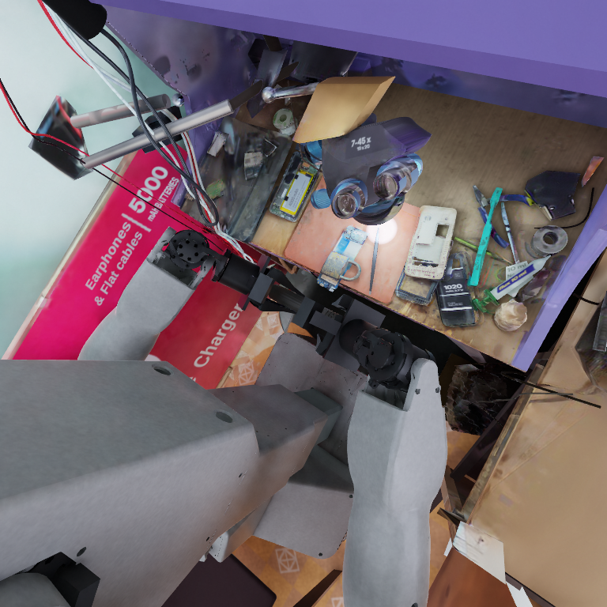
<question>Where along the depth axis is the flux syringe at (522, 276), counting from the camera? Report lengths in meters.</question>
<answer>0.606 m</answer>
<question>Give the true size of the black phone at (452, 288) along its longest axis. Report lengths in meters.</question>
<answer>0.119 m</answer>
